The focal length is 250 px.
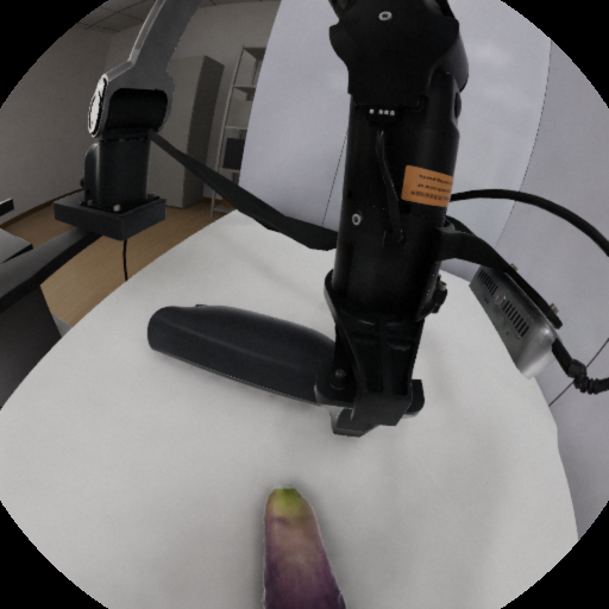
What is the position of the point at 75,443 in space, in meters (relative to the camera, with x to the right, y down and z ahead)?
(-0.154, 0.093, 0.098)

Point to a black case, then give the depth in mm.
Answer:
(282,349), 167 mm

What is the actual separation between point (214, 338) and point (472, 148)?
56.1cm

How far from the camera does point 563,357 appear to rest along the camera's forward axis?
2.35 inches

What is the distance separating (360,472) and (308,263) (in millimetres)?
290

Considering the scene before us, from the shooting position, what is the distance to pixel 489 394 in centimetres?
22.5

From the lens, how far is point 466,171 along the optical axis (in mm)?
386

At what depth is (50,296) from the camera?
101.0 cm

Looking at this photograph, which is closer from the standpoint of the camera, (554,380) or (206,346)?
(206,346)

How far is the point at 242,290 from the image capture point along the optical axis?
277mm

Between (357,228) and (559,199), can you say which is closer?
(357,228)

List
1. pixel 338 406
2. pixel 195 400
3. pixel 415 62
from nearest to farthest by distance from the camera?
1. pixel 415 62
2. pixel 338 406
3. pixel 195 400

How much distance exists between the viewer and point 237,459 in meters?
0.133

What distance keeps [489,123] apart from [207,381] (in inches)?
25.09

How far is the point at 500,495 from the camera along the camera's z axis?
12.4 cm

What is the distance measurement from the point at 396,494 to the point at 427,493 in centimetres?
2.7

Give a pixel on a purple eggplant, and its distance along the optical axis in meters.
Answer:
(299, 572), 0.063 meters

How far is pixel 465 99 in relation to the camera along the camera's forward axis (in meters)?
0.300

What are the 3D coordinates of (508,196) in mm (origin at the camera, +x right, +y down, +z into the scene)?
(94, -50, 80)
